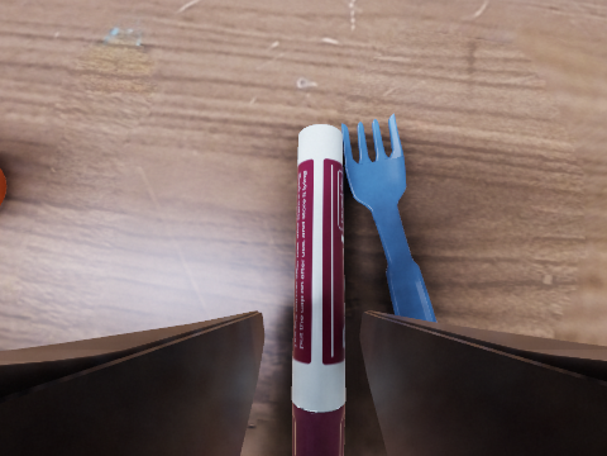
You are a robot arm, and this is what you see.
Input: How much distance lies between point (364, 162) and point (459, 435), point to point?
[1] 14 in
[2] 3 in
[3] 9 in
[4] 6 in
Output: 2
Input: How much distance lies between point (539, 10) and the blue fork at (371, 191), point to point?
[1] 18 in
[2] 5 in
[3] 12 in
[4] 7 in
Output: 2
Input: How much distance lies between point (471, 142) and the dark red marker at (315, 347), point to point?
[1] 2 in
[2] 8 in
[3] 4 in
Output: 3
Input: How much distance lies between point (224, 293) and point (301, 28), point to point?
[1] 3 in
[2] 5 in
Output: 2
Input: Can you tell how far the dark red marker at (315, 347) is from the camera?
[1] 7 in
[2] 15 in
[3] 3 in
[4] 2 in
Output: 3
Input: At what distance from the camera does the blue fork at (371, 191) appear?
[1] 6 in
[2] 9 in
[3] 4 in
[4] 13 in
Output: 3
